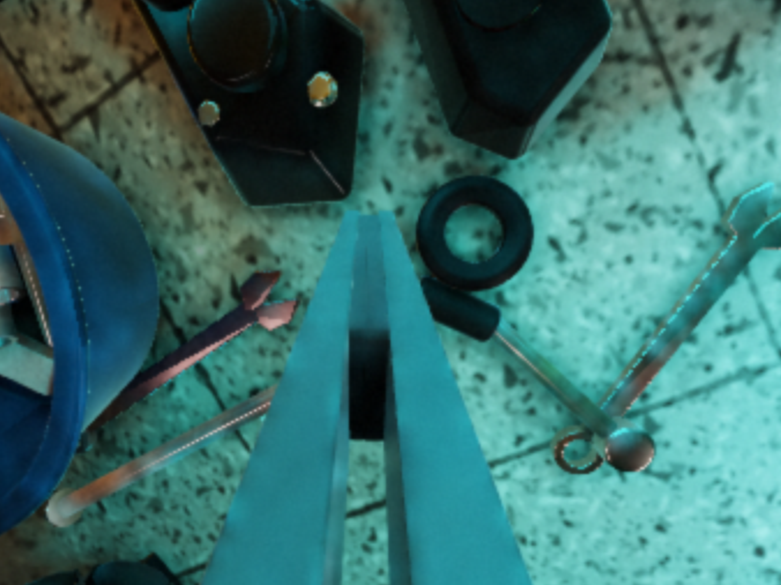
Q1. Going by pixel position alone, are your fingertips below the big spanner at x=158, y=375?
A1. no

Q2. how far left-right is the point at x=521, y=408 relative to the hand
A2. 0.091 m right

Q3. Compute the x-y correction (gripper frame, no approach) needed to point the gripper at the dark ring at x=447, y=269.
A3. 0.040 m right, 0.040 m down

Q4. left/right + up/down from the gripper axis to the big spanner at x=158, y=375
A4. 0.138 m left, 0.125 m down

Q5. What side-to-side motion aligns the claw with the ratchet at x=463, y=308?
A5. 0.049 m right

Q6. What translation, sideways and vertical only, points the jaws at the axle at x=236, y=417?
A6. 0.081 m left, 0.139 m down

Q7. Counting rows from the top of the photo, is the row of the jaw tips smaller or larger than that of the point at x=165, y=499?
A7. smaller

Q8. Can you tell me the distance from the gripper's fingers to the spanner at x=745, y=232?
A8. 0.201 m

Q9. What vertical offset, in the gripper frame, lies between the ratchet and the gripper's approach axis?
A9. 0.059 m down

